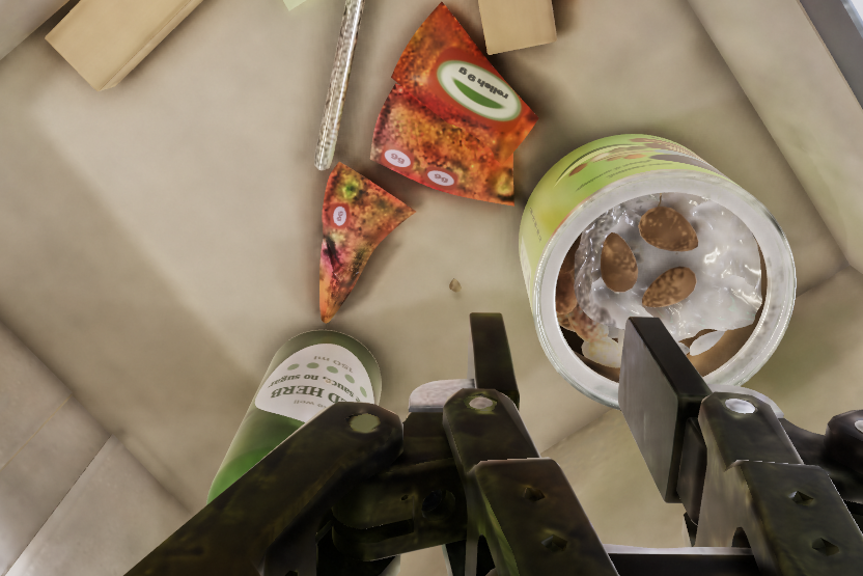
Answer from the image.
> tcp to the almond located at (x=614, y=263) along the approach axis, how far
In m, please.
0.103 m more.
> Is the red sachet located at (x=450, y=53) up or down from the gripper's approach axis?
Move up.
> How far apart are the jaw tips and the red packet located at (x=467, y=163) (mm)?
The gap is 144 mm.
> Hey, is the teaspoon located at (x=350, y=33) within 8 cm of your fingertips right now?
No
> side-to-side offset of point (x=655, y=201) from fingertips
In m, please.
Estimate: 0.050 m to the right.
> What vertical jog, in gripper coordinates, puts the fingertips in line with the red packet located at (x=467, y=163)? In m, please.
It's 0.012 m up in the gripper's frame.
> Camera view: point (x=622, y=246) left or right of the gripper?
That's right.
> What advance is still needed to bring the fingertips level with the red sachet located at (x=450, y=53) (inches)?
Around 5.6 in to go.
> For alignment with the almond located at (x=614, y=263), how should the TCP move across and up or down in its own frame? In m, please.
Move the gripper 0.037 m to the right and 0.015 m down.
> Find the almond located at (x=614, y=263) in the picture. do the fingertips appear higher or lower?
In the picture, the fingertips appear lower than the almond located at (x=614, y=263).
